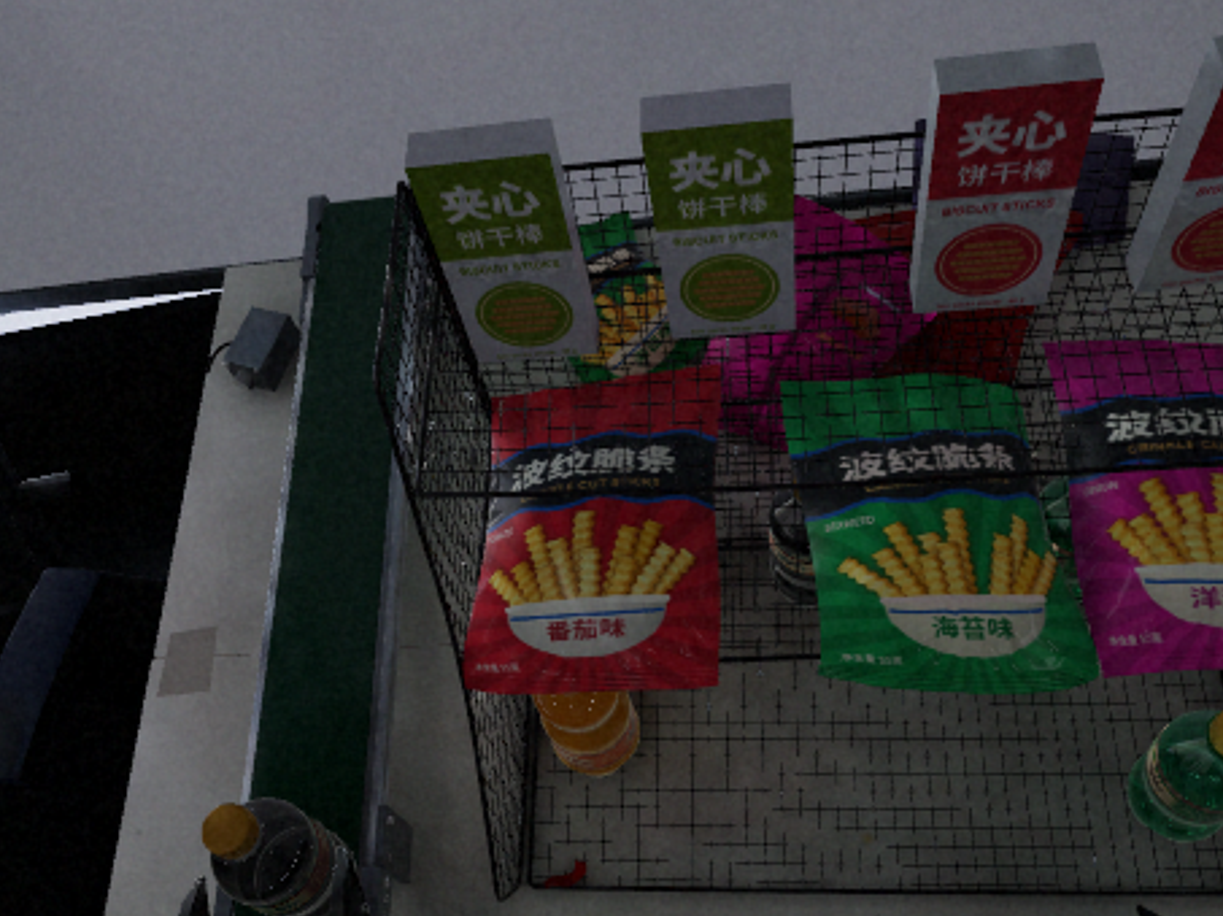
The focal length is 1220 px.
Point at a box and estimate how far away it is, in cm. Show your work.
Pixel: (476, 204)
Opposite edges: (437, 258), (574, 226)
Size in the image = √((574 − 437)² + (258 − 226)²) = 141 px
Physical size ≈ 6.6 cm
Depth = focal length × physical size / size in the image = 1220 × 6.6 / 141 = 57.1 cm
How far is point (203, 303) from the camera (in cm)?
157.0
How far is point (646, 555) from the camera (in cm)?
68.4
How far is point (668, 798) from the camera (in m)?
0.865
